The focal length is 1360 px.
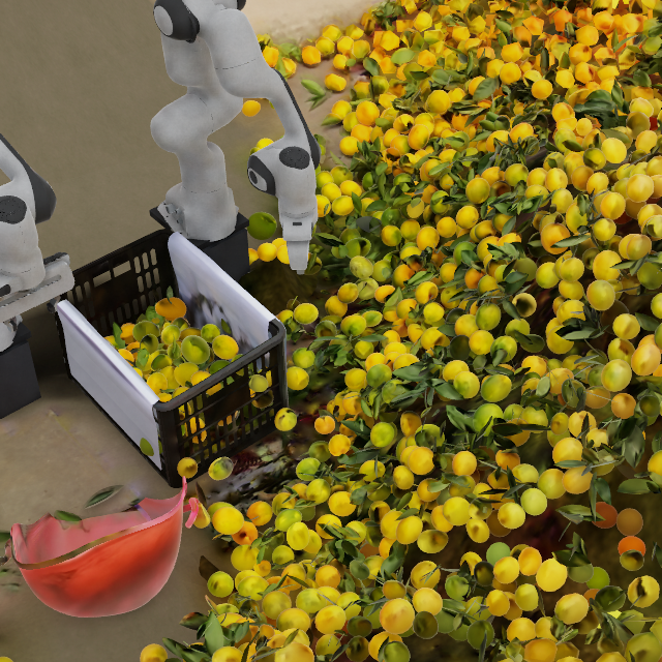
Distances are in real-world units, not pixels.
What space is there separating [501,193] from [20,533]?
1377 mm

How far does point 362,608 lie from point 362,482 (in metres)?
0.340

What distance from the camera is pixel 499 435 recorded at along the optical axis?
2.685m

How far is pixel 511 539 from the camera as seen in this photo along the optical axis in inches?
108.08

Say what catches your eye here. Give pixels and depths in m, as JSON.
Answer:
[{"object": "white liner", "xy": [132, 395], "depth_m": 2.960}, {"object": "red container", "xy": [107, 558], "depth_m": 2.656}, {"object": "orange", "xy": [177, 307], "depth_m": 3.341}]

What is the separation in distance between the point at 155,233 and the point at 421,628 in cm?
128.2

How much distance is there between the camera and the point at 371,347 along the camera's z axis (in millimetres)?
3225

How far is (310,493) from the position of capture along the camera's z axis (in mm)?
2934

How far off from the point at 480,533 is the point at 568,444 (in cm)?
24.4

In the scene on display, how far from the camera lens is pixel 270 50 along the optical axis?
14.060 ft

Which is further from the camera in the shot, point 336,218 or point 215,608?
point 336,218

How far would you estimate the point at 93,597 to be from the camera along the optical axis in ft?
8.966

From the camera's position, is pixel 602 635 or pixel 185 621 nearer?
pixel 602 635

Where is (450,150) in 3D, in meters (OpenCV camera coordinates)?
(0.319, -0.482, 3.628)

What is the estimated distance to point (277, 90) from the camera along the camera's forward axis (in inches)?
118.69

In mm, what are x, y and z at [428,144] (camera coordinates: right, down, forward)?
(266, -508, 3691)

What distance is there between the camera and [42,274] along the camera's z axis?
2689 mm
